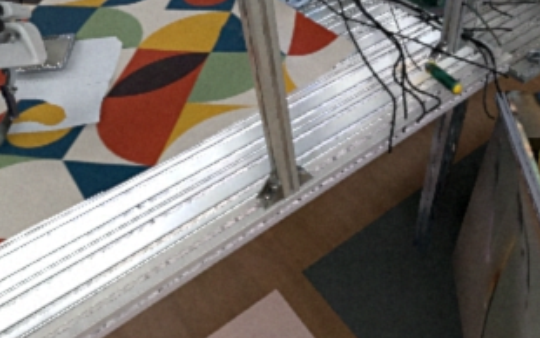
Between the surface at x=206, y=13 and the surface at x=323, y=326, the one lying at greater depth is the surface at x=323, y=326.
Measured from the camera, the surface at x=298, y=211 is 1.64m away.
In this image, the depth of the surface at x=258, y=229 is roughly 0.74m.
